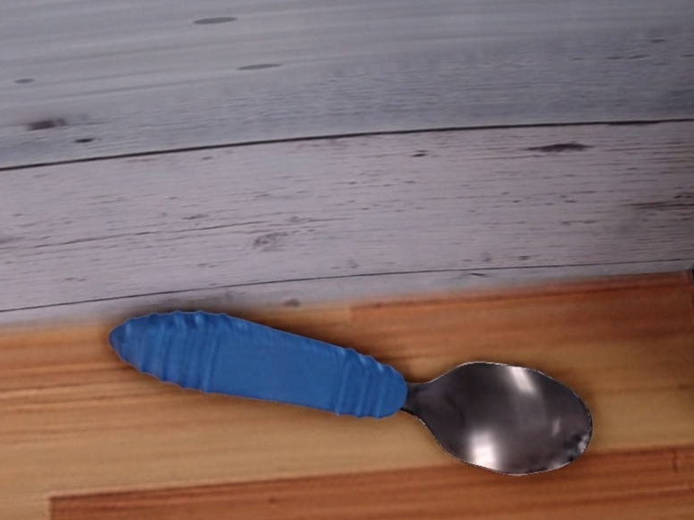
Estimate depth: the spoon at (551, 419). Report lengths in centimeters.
37.5 cm.
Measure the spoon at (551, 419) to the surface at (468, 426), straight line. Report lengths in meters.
0.023 m.
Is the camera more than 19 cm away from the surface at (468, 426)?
Yes.
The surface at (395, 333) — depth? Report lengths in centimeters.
38.6 cm.
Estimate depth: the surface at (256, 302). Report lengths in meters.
0.388 m.
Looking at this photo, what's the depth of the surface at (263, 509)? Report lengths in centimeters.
37.0 cm.
